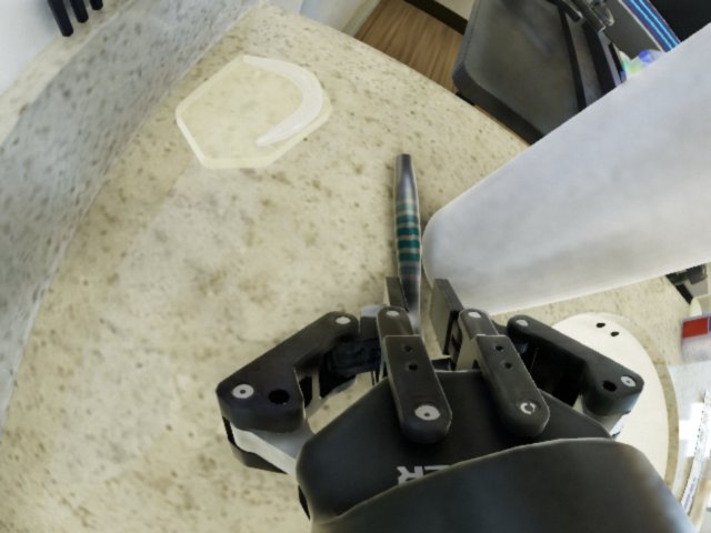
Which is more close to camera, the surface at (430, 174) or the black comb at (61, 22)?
The black comb at (61, 22).

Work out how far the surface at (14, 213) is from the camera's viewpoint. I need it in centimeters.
Around 8.5 centimeters.

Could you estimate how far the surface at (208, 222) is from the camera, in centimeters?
Around 16.2 centimeters.

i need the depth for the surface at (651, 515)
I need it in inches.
Around 1.0 inches.

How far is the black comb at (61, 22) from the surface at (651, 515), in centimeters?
Around 18.6 centimeters.

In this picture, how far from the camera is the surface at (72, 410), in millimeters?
Around 116 millimeters.

